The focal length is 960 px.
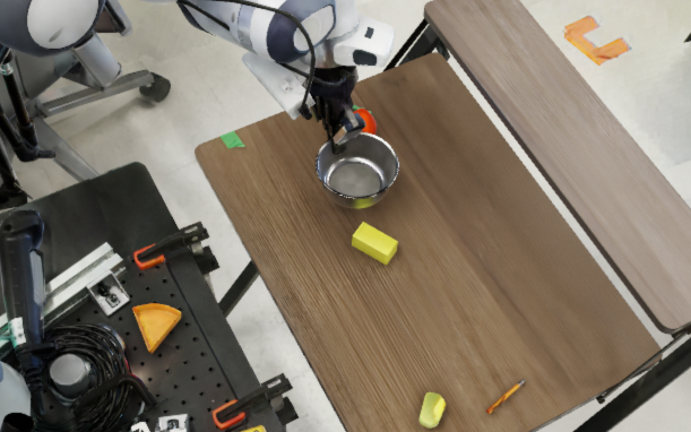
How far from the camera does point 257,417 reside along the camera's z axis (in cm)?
125.8

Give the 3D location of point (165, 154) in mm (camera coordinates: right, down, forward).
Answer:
(-436, -149, 2334)

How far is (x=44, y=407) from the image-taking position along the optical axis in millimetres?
1245

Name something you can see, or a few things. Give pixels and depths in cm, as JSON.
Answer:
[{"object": "bar clamp", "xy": [284, 415], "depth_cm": 131.5}, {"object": "silver metal container", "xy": [362, 165], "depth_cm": 141.5}, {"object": "black handle", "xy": [24, 232], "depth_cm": 133.3}, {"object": "grey cylinder", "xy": [78, 373], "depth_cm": 120.5}]

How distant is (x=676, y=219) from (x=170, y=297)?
0.71 m

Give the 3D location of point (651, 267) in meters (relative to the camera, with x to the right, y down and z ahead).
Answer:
(0.405, 0.068, 1.251)

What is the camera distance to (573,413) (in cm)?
201.8

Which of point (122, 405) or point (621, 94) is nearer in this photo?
point (122, 405)

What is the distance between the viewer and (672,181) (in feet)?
7.70

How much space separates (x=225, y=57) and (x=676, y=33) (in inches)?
48.33

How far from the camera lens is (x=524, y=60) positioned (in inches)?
56.45

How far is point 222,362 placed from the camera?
1297 millimetres

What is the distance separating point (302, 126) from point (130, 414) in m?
0.53

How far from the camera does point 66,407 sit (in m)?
1.25

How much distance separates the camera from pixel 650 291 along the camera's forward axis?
123.2 cm

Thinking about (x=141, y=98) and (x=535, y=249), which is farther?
(x=141, y=98)

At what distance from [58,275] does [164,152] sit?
1.01 m

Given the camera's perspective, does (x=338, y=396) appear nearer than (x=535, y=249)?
Yes
